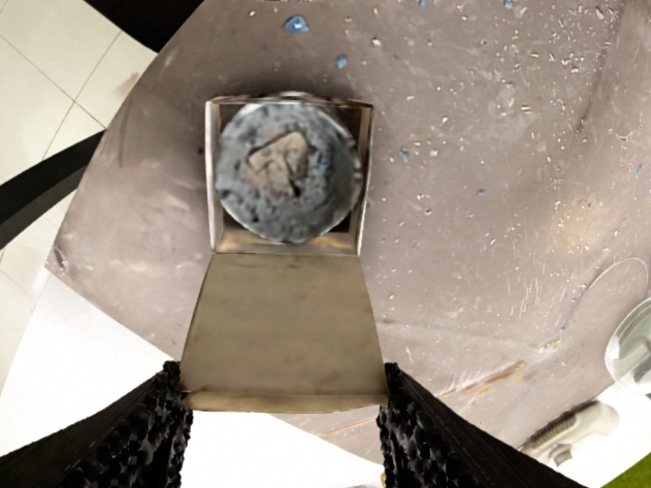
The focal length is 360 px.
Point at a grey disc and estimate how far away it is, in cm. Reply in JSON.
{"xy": [262, 162], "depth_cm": 12.7}
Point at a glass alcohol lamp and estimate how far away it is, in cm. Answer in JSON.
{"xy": [644, 355], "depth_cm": 14.7}
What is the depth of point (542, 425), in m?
0.232
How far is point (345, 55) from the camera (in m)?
0.111
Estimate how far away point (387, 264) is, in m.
0.152
